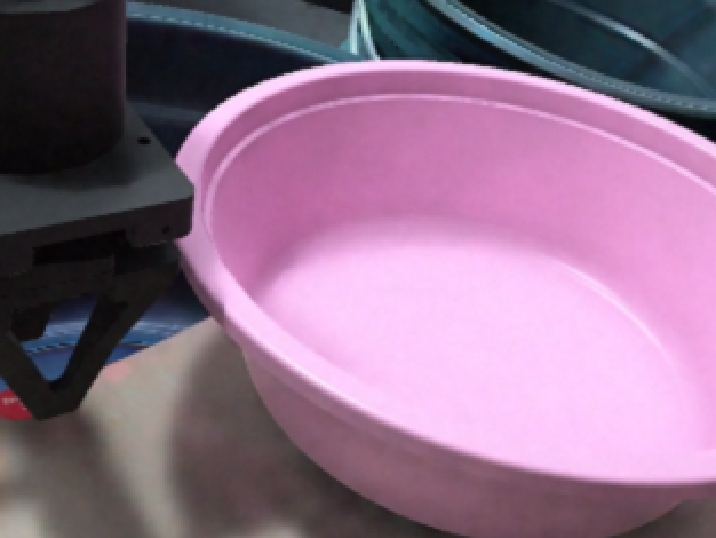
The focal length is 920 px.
<question>Give the depth of the pink plastic basin located at 598,349 relative to the camera. Report lengths in metres.</question>
<answer>approximately 0.398 m</answer>
<question>Which of these two is further from the camera: the spot at pixel 312,138, the spot at pixel 383,461?</question>
<answer>the spot at pixel 312,138</answer>
<question>Which of the spot at pixel 165,250 and the spot at pixel 309,509 is the camera farther from?</question>
<answer>the spot at pixel 309,509</answer>
